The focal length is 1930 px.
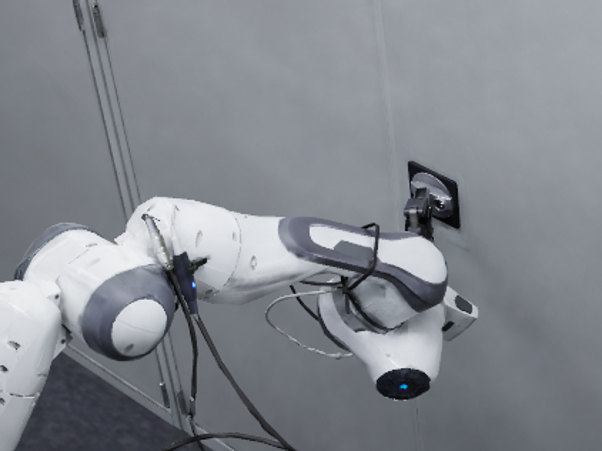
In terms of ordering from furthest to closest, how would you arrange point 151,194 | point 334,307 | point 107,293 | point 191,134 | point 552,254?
point 151,194
point 191,134
point 552,254
point 334,307
point 107,293

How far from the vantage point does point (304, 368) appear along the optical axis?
3.266 metres

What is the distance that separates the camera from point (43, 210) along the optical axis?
363.6 centimetres

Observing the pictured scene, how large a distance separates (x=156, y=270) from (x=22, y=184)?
1542 millimetres

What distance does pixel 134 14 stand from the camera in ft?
9.856

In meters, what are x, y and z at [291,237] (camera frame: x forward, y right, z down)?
(2.259, -0.011, 0.014)

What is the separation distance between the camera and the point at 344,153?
9.203ft

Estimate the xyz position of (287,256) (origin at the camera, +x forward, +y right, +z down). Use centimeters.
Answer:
(225.8, -1.6, 3.6)

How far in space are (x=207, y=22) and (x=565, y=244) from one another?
2.195 feet

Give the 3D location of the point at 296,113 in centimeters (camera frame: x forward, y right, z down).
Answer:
(283.7, -0.7, -16.4)

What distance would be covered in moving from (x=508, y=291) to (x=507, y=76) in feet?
1.279

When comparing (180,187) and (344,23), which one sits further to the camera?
(180,187)

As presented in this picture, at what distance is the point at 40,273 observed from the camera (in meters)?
2.182

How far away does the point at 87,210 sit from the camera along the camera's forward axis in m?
3.501

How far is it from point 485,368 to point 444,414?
0.183 meters

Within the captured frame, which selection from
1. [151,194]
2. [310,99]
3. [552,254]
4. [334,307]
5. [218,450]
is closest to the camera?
[334,307]

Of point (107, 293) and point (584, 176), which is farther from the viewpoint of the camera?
point (584, 176)

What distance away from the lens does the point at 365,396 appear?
316.8 centimetres

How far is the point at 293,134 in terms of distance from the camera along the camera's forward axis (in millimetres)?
2875

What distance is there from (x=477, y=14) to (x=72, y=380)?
1738 millimetres

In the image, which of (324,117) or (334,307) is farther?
(324,117)

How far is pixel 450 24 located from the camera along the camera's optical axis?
245.0cm

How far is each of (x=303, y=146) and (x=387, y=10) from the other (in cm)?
40.2
